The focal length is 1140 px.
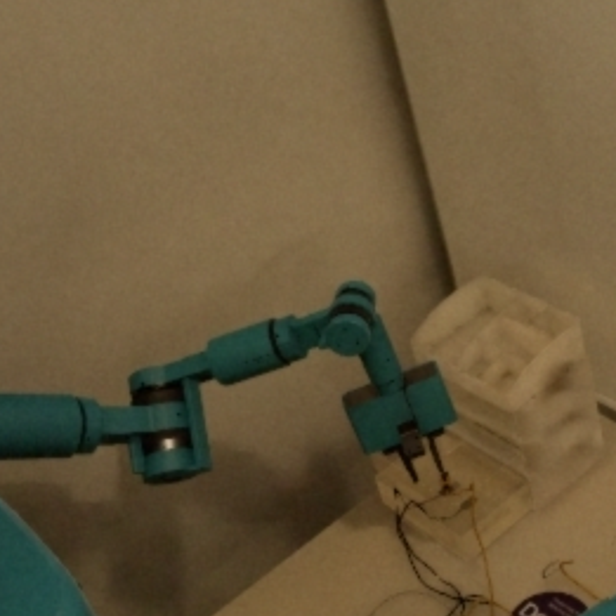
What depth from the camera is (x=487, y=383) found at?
1.694 metres

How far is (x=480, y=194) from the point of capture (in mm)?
1850

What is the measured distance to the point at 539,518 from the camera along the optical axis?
174.9 cm

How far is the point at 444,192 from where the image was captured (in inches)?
76.18

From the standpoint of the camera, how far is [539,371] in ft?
5.410

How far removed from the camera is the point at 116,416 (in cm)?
150.9

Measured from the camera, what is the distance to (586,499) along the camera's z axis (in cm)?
175.1

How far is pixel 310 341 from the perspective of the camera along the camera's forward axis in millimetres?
1507

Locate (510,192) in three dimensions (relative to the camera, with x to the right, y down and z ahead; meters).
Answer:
(0.321, -0.183, 1.776)

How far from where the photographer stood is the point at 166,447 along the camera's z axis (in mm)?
1521
